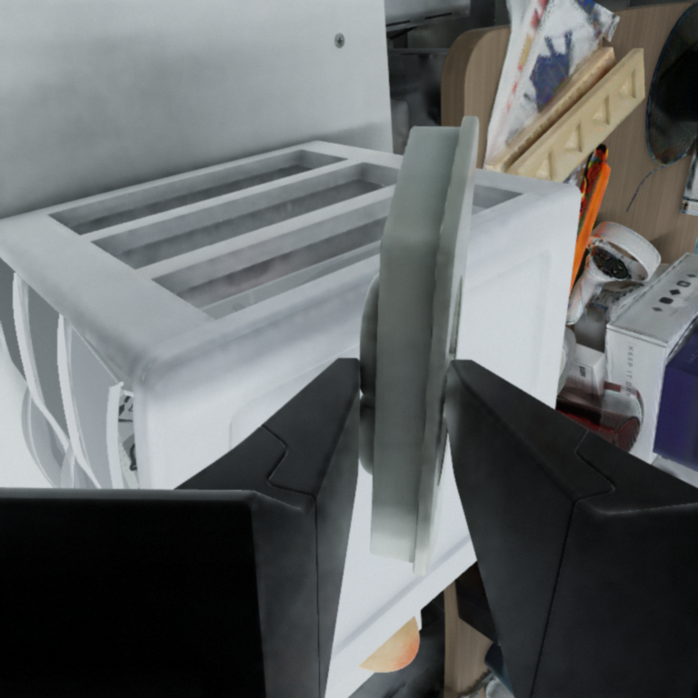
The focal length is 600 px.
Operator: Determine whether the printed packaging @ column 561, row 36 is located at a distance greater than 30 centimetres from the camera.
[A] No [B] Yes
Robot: B
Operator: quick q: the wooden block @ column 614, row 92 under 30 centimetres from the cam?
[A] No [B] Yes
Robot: A
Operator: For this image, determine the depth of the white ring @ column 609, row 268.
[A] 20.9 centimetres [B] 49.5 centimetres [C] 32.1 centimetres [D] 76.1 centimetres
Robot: D
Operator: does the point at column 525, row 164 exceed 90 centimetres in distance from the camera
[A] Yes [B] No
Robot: B
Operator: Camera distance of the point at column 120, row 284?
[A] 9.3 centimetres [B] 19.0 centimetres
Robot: B
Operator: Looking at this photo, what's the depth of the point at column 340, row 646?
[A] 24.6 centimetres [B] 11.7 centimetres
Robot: A
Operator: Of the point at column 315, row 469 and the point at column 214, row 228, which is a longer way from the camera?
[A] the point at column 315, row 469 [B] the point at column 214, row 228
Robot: B
